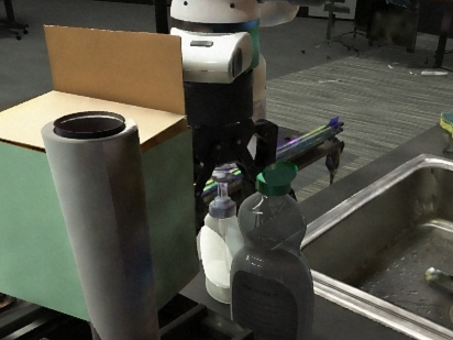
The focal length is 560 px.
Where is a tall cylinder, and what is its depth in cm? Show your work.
Location: (126, 292)
Endpoints: (75, 263), (151, 246)
Apparent size = √((151 − 75)² + (263 − 246)²) = 78 px
Actual size ≈ 4.8 cm
Depth = focal length × actual size / apparent size = 560 × 4.8 / 78 = 34.5 cm
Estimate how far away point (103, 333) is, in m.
0.383
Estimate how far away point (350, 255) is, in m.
0.973
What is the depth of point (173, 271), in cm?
51.9
